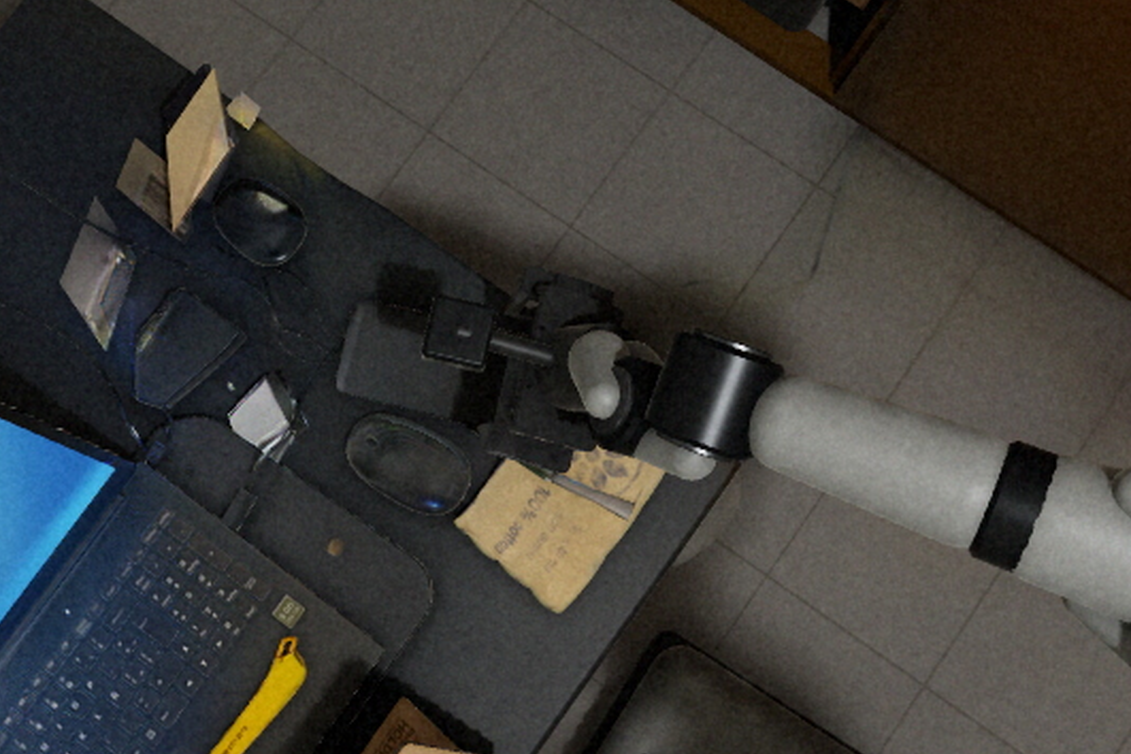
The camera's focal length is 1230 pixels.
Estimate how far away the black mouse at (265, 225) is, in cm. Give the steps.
True size ~ 7.6 cm
Opposite edges: (221, 190), (295, 249)
Size in the image = sqrt((295 - 221)**2 + (249 - 190)**2) = 95 px
Distance from the camera = focal length * true size / size in the image = 1230 * 7.6 / 95 = 98.4 cm
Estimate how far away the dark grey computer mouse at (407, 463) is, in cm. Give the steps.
True size ~ 10.1 cm
Opposite edges: (349, 434), (466, 493)
Size in the image = sqrt((466 - 349)**2 + (493 - 434)**2) = 131 px
Distance from the camera = focal length * true size / size in the image = 1230 * 10.1 / 131 = 94.8 cm
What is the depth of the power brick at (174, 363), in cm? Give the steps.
True size ~ 9.0 cm
Opposite edges: (144, 404), (214, 310)
Size in the image = sqrt((214 - 144)**2 + (404 - 310)**2) = 117 px
Distance from the camera = focal length * true size / size in the image = 1230 * 9.0 / 117 = 94.6 cm
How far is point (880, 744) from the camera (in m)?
1.656
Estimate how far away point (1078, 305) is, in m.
1.738
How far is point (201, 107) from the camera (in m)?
0.941
